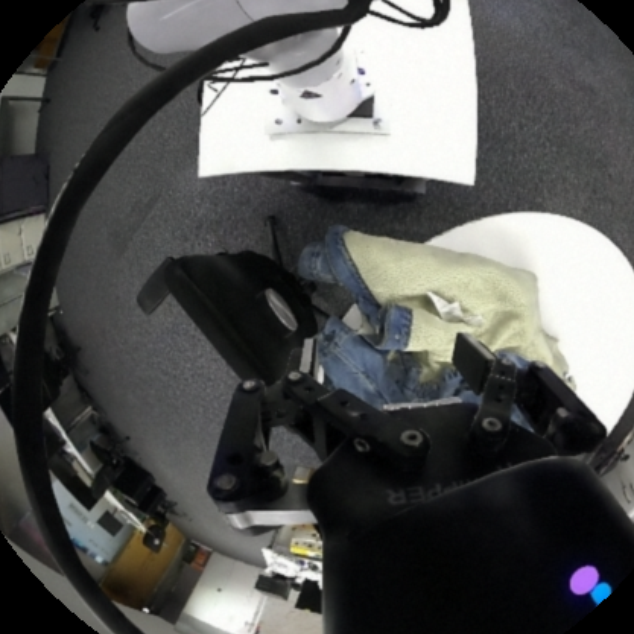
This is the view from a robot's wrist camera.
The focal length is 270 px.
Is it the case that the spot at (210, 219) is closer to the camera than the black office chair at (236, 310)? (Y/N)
N
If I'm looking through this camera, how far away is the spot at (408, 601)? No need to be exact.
2 cm
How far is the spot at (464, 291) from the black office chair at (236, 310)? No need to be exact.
42 cm
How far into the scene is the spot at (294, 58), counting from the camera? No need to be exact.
21 cm
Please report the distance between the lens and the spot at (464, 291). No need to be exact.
46 cm
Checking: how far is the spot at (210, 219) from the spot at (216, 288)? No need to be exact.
113 cm
